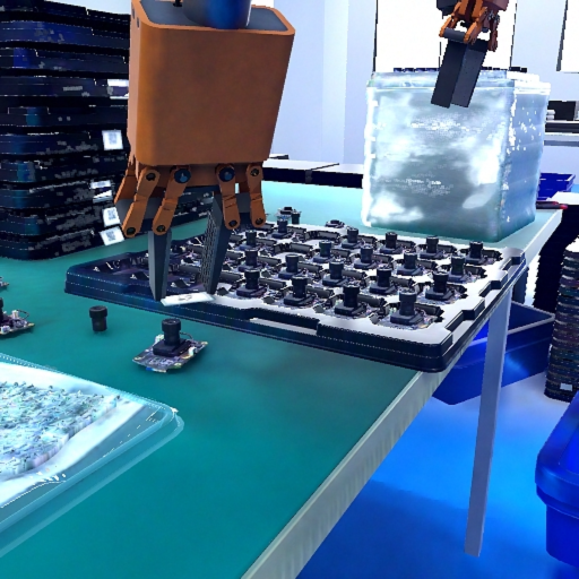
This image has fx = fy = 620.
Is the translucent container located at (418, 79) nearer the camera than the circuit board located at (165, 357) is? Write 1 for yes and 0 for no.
0
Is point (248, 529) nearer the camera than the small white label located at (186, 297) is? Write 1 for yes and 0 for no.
1
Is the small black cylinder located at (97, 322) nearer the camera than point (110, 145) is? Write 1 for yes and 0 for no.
1
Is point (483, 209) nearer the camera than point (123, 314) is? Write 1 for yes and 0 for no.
0
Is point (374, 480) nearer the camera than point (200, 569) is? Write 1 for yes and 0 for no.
0
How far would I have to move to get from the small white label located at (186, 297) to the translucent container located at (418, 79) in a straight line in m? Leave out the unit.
0.56
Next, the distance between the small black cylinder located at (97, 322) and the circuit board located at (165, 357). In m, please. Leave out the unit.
0.09
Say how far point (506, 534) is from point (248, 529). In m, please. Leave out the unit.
1.33
